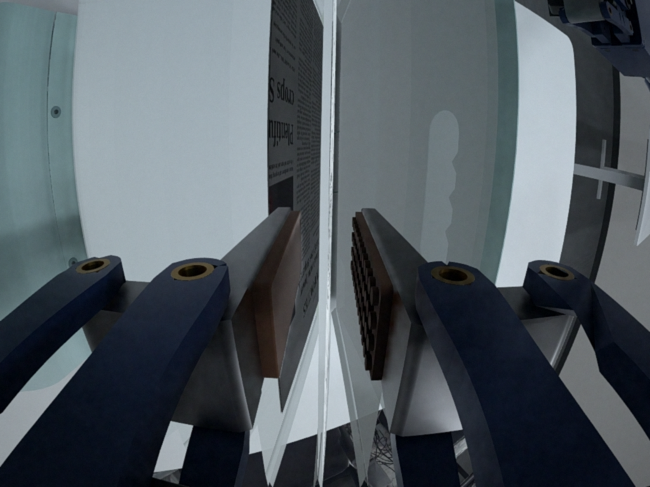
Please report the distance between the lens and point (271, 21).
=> From where the picture was taken, point (271, 21) is about 11.2 cm away.
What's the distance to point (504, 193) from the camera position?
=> Along the camera's viewing axis, point (504, 193) is 12.1 cm out.
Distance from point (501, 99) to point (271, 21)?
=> Going straight from point (271, 21) to point (501, 99) covers 10.6 cm.
